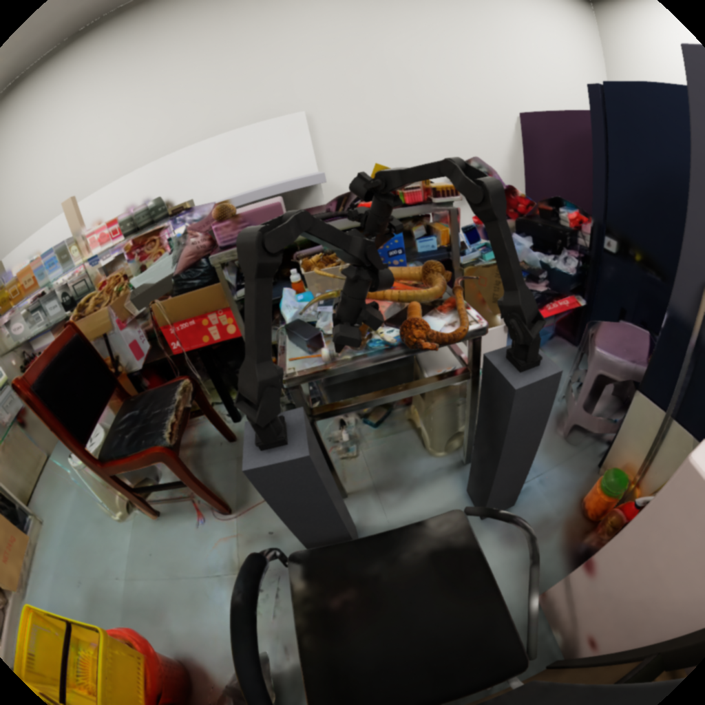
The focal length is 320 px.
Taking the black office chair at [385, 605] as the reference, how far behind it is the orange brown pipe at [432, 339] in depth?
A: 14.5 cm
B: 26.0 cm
B
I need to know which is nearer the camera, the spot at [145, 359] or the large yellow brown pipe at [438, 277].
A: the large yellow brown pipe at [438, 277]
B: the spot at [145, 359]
A
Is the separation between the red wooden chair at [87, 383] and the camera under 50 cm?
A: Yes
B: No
B
